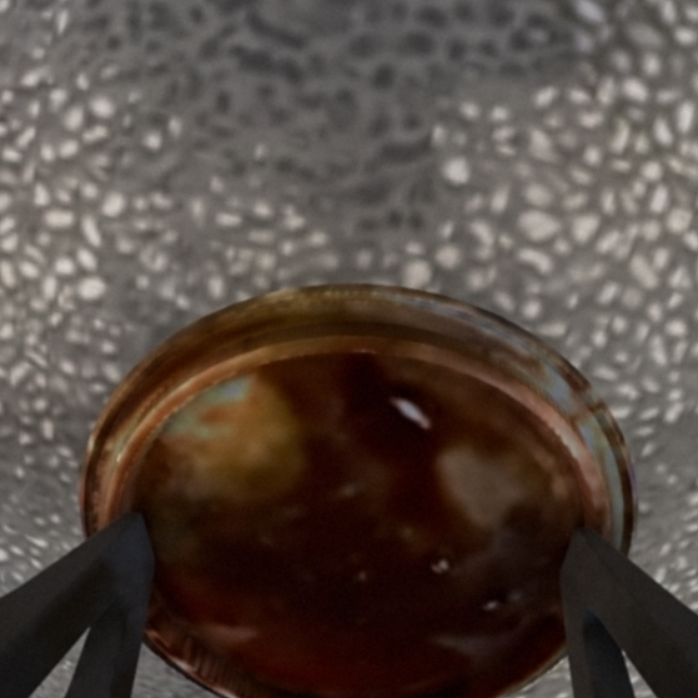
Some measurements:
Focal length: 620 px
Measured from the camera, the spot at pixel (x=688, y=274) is 0.15 metres away.
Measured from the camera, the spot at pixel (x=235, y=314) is 0.09 metres away.
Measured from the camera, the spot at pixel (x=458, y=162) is 0.14 metres away.
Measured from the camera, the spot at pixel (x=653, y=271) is 0.15 metres away.
